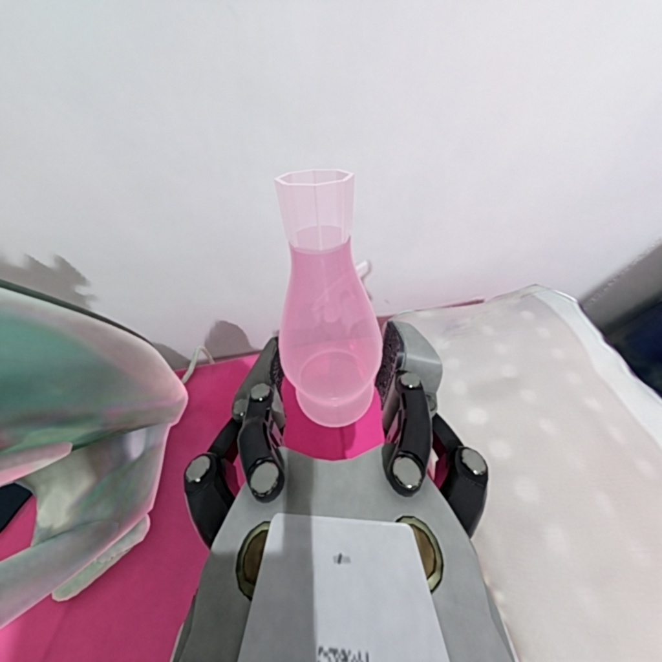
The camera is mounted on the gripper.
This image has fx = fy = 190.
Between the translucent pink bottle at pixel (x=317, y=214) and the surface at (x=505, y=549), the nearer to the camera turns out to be the translucent pink bottle at pixel (x=317, y=214).
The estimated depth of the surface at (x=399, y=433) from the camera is 6.9 cm.
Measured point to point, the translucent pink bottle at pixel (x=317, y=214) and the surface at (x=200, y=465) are 9.3 cm apart.
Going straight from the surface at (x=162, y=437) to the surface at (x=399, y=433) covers 19.5 cm.
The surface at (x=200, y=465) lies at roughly 6.9 cm from the camera.
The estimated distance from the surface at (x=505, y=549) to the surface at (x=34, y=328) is 25.6 cm.
